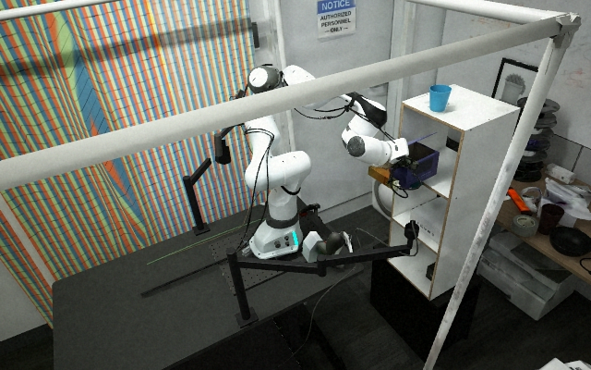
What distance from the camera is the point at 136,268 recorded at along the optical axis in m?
1.596

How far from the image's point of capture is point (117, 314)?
55.74 inches

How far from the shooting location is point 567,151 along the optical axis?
7.105 feet

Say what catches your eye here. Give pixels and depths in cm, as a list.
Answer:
- blue cup (437, 97): 140.9 cm
- filament spool (541, 143): 209.9 cm
- black bowl (581, 241): 175.2 cm
- dark cup (553, 214): 181.8 cm
- white plastic bag (571, 198): 189.2 cm

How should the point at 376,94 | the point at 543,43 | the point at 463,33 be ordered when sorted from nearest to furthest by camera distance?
1. the point at 543,43
2. the point at 463,33
3. the point at 376,94

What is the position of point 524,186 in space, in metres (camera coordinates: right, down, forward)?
(1.272, 0.008, 2.142)

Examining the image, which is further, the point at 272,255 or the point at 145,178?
the point at 145,178

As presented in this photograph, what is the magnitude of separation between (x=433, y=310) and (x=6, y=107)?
84.84 inches

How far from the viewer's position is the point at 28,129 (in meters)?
1.769

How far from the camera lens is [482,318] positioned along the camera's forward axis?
230.0cm

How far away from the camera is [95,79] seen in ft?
5.881

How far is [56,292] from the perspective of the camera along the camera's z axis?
1519 mm

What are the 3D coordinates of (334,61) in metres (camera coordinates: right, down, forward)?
(0.258, -0.811, 2.540)

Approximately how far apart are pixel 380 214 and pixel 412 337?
46.24 inches

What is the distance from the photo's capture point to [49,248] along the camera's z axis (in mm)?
2109

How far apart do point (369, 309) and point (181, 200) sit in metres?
1.340

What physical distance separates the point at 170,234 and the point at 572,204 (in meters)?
2.200

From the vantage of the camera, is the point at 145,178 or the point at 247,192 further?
the point at 247,192
